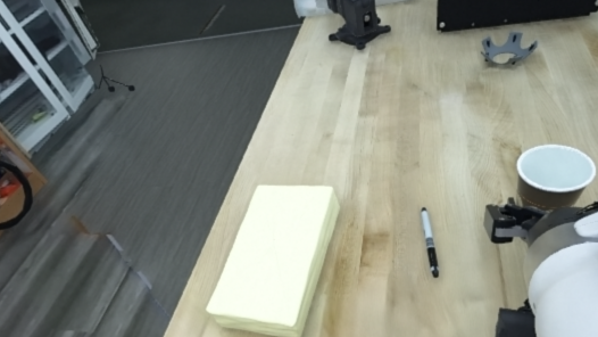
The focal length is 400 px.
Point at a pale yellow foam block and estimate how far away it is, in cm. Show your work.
Location: (298, 239)
Opposite edges: (234, 243), (320, 270)
Apparent size = √((320 - 234)² + (270 - 243)²) = 90 px
Physical size ≈ 13.9 cm
Distance from the camera = focal length × physical size / apparent size = 400 × 13.9 / 90 = 61.8 cm
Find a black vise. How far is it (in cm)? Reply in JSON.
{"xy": [351, 7], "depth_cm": 99.6}
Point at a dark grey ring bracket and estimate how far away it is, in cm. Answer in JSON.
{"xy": [493, 49], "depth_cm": 89.8}
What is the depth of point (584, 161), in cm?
51.1
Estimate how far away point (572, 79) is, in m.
0.787
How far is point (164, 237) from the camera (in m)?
2.063
